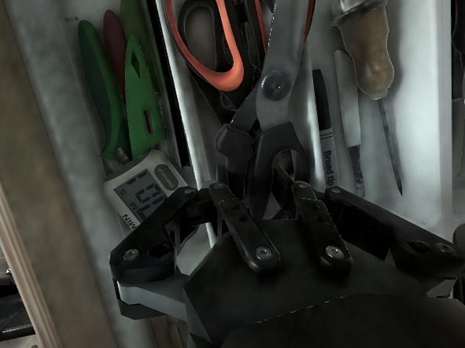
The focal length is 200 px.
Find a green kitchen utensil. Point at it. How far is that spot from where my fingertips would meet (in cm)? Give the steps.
Where the fingertips would meet: pixel (247, 174), depth ≈ 17.0 cm
Green kitchen utensil: pixel (138, 100), depth ≈ 16.8 cm
Forward = object depth - fingertip depth = 16.8 - 17.0 = -0.2 cm
Right of the fingertips ≈ -9.3 cm
Down from the fingertips ≈ -6.3 cm
Distance = √(forward² + right² + down²) = √((-0.2)² + (-9.3)² + (-6.3)²) = 11.2 cm
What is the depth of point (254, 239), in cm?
7.4
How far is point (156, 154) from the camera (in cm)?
16.7
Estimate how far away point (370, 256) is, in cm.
7.7
